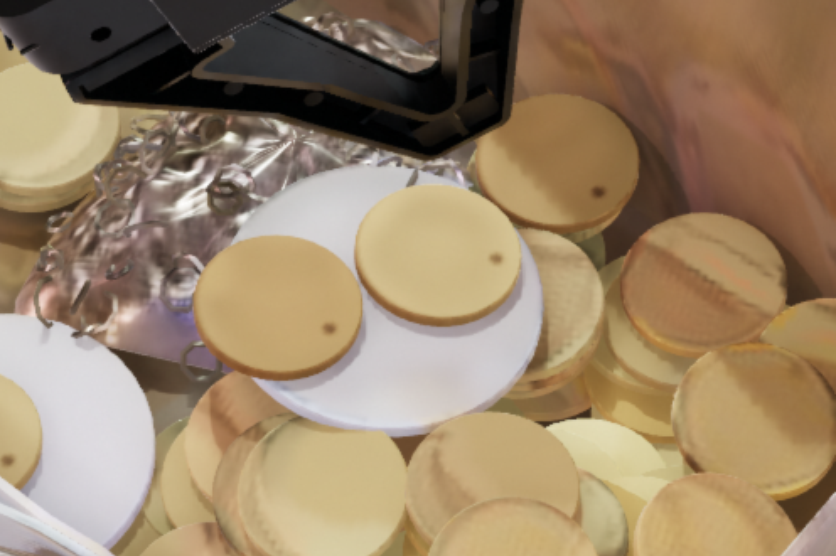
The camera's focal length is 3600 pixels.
1. Hey, how wide's the wooden disc at [422, 282]? [m]
0.027
2. From this vantage point, how far off is the wooden disc at [422, 282]? [m]
0.570
